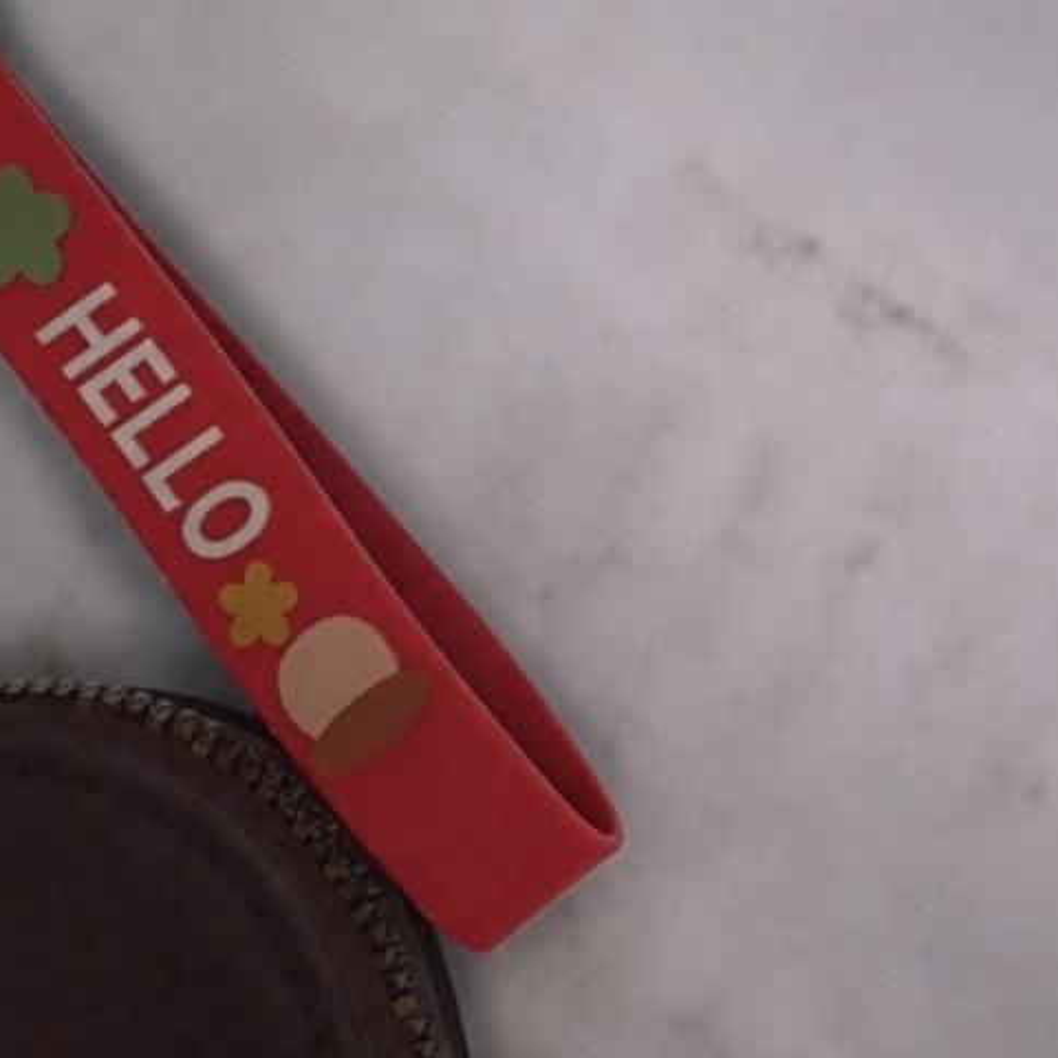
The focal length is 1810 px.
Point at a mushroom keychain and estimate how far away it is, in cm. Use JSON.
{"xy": [7, 245], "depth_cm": 16.8}
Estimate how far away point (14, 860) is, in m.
0.158
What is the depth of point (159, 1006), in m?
0.157
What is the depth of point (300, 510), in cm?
16.2
